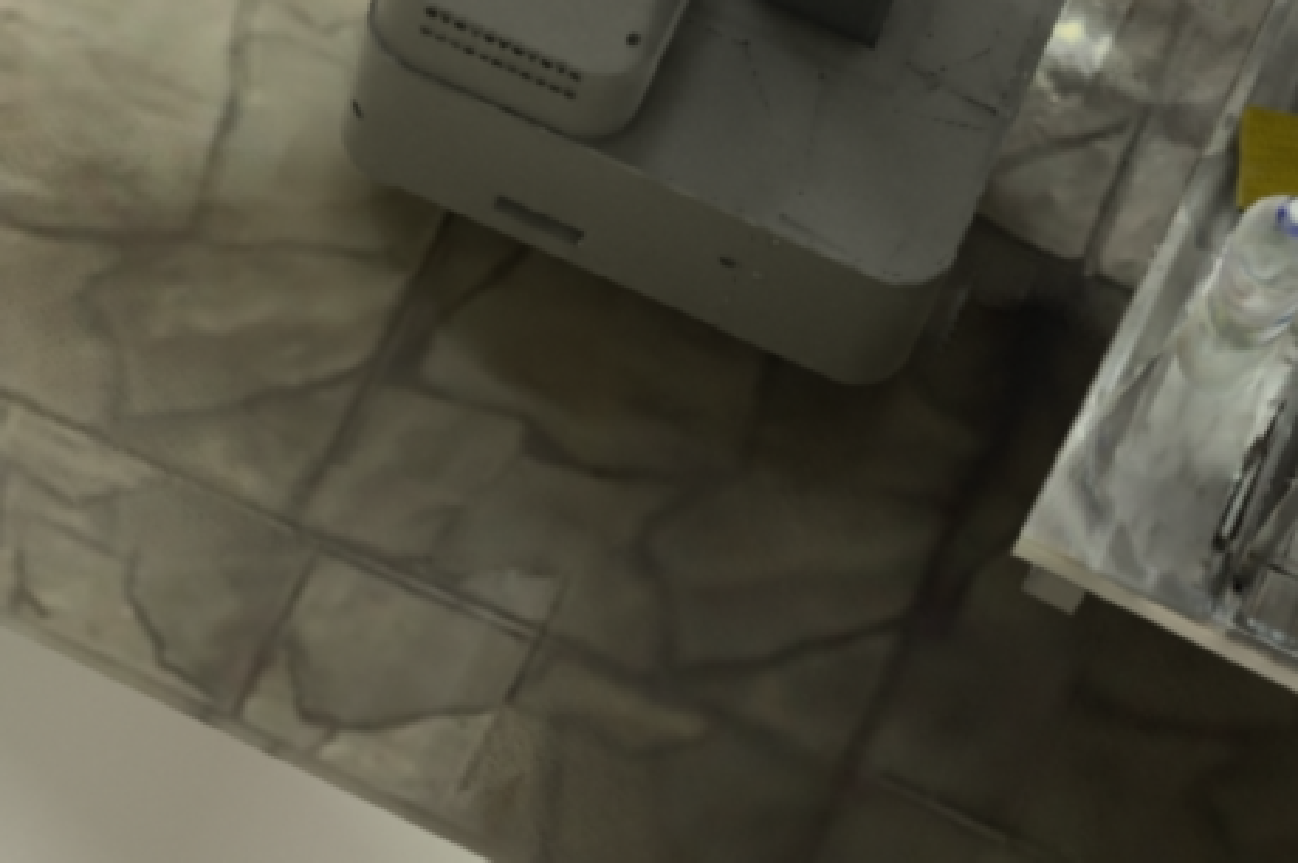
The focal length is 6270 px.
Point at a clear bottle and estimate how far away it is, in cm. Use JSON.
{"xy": [1268, 294], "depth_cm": 402.8}
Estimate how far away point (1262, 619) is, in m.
4.099
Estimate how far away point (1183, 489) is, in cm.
413.0
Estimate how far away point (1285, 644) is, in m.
4.089
